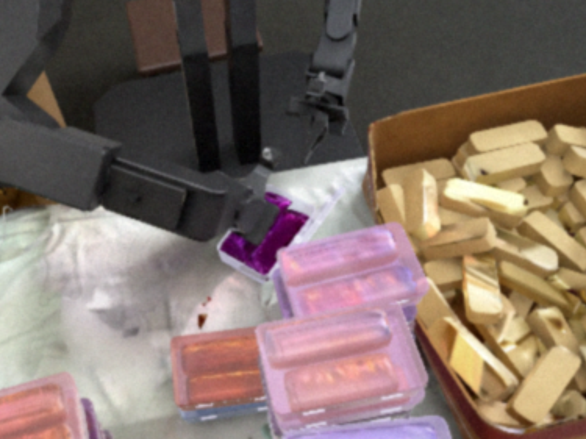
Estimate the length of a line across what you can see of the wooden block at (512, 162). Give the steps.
True size ≈ 12.2 cm
Opposite edges: (462, 175), (544, 154)
Size in pixels = √((544 − 462)² + (175 − 154)²) = 85 px
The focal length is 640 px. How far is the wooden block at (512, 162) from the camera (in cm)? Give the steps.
Distance = focal length × true size / size in pixels = 640 × 12.2 / 85 = 91.9 cm
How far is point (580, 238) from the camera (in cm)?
95.2
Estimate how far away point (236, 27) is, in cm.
114.3
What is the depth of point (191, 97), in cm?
126.4
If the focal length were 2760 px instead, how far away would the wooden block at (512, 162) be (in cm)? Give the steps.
Distance = focal length × true size / size in pixels = 2760 × 12.2 / 85 = 396.1 cm
